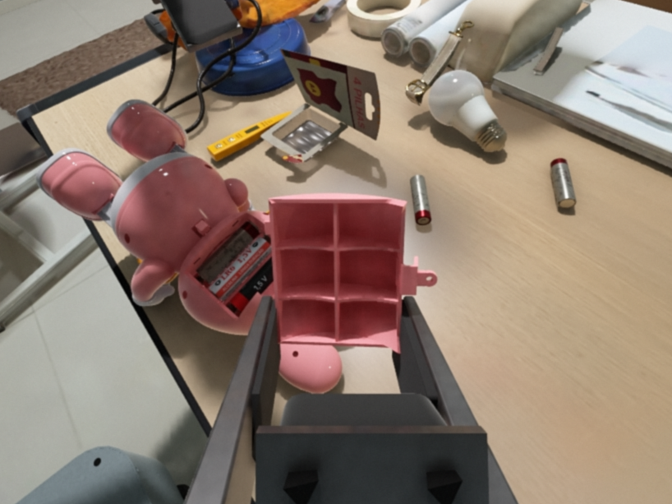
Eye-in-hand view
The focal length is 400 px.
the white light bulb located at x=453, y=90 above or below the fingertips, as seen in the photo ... above
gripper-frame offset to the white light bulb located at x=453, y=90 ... 0.120 m to the right, 0.083 m up, 0.269 m forward
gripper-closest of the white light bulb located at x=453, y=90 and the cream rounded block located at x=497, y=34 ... the white light bulb
